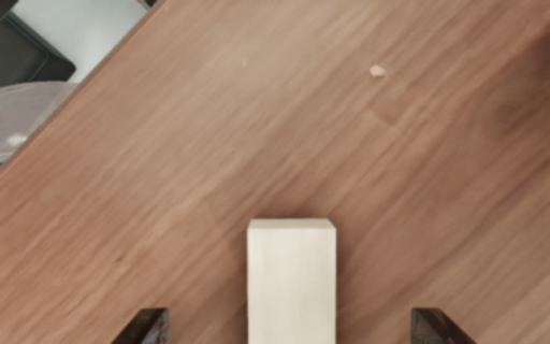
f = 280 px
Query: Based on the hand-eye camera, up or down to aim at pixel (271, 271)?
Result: Up
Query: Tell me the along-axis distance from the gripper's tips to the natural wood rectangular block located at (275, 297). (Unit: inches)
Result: 0.2 in
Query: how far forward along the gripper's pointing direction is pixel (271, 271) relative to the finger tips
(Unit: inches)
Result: 0.2 in
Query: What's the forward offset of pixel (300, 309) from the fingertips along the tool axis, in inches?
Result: 0.2 in
